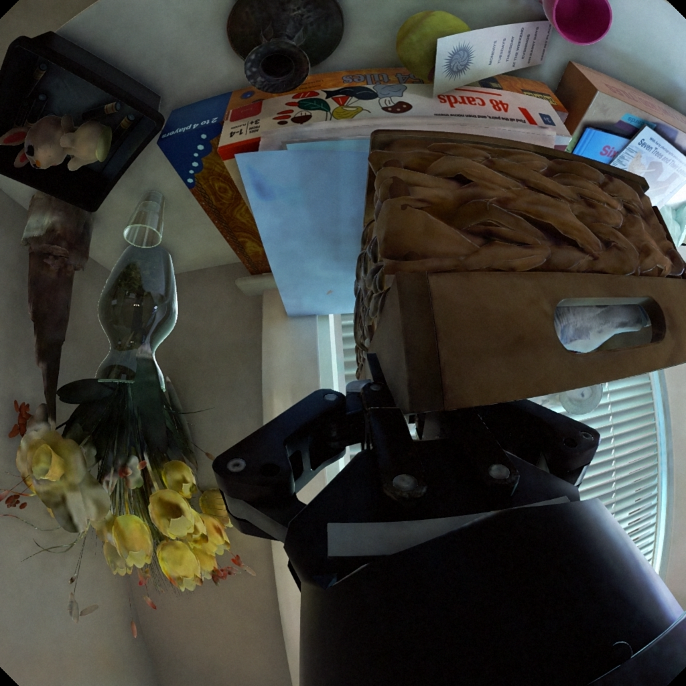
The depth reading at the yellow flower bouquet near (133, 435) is 36.7 centimetres.
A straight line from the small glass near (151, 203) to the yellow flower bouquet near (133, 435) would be 30.4 centimetres long.
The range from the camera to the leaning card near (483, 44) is 14.8 centimetres.
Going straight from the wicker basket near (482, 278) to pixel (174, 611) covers 66.5 centimetres.
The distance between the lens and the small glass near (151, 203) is 32.6 centimetres.
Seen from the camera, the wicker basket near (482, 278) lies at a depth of 10.3 centimetres.
